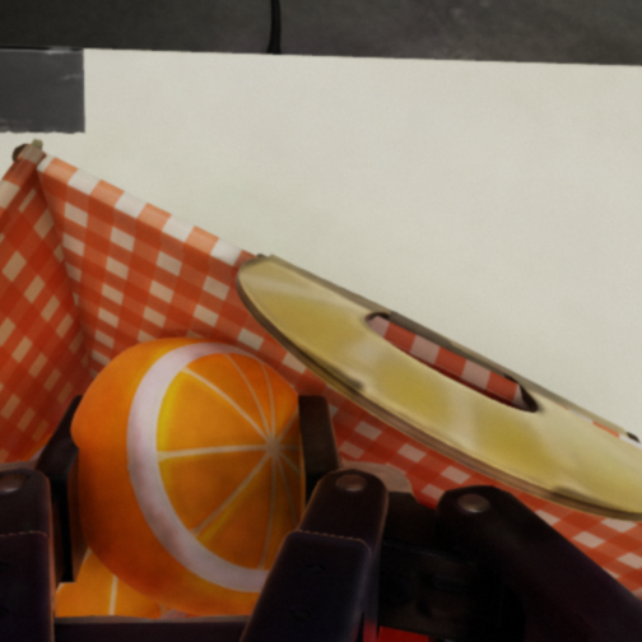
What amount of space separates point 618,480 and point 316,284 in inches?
2.37

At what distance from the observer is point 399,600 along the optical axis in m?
0.129

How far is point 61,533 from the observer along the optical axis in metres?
0.139

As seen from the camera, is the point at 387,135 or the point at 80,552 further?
the point at 387,135

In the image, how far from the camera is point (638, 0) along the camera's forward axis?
54.12 inches

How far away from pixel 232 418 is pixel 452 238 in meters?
0.145

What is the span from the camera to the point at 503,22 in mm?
1305

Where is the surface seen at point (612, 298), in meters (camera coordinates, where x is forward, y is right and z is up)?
(0.278, 0.099, 0.008)

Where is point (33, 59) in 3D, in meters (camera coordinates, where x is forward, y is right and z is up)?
(0.262, -0.099, 0.091)

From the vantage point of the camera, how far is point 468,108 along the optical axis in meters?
0.291

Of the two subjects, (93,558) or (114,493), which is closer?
(114,493)

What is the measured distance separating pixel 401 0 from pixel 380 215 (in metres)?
1.128

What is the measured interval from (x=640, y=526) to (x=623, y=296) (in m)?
0.129

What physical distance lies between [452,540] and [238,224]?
15.7 centimetres

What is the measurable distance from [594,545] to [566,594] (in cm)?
7.9

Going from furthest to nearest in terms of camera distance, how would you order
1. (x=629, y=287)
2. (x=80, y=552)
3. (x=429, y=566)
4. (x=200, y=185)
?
(x=629, y=287)
(x=200, y=185)
(x=80, y=552)
(x=429, y=566)

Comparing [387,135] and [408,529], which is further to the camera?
[387,135]

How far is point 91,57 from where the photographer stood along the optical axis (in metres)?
0.267

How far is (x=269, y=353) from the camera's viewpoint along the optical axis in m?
0.167

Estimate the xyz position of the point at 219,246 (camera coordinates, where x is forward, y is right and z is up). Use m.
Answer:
(0.150, -0.019, 0.014)

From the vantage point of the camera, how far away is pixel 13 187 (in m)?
0.144

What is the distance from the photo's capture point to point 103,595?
17.4 cm

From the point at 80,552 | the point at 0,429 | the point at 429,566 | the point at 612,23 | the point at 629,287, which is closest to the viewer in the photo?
the point at 429,566
